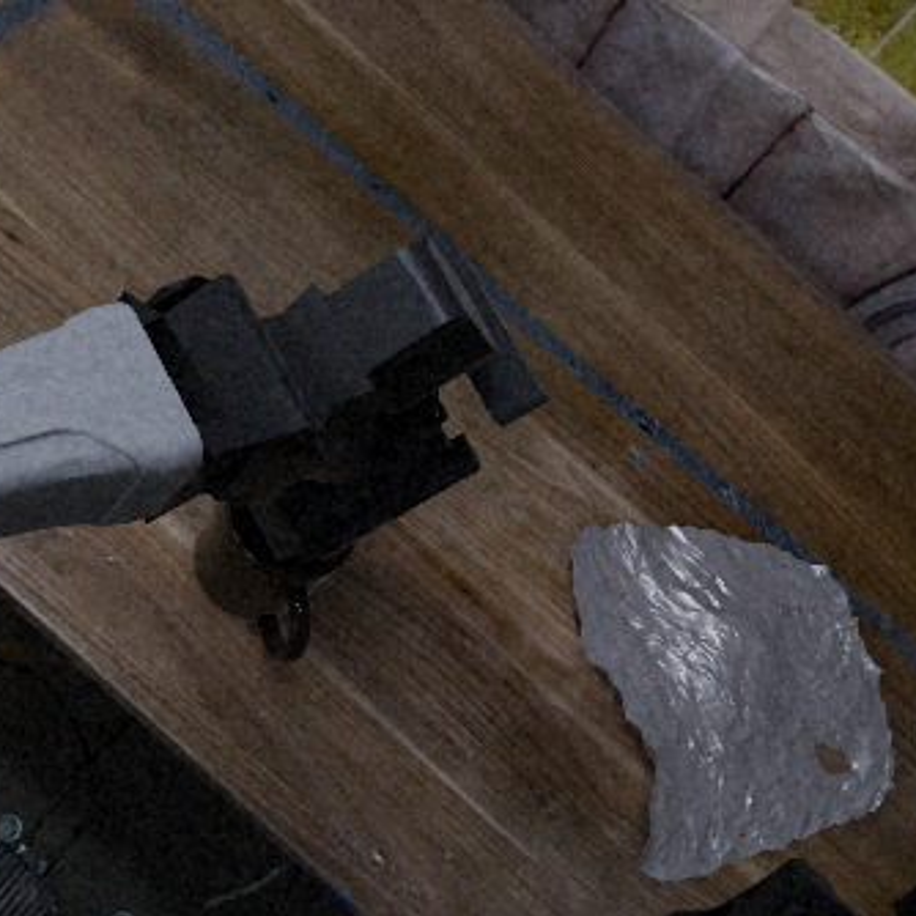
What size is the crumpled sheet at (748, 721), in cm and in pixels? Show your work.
Physical size ≈ 25.5 cm
Edge pixels: (700, 529), (780, 849)
Apparent size = √((780 - 700)² + (849 - 529)²) = 330 px
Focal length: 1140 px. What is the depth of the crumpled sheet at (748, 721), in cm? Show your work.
Distance from the camera = focal length × physical size / apparent size = 1140 × 25.5 / 330 = 88.1 cm
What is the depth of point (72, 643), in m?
0.761
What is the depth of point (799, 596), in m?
0.948
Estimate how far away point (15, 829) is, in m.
1.199
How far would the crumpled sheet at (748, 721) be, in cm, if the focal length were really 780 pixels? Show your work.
Distance from the camera = focal length × physical size / apparent size = 780 × 25.5 / 330 = 60.3 cm
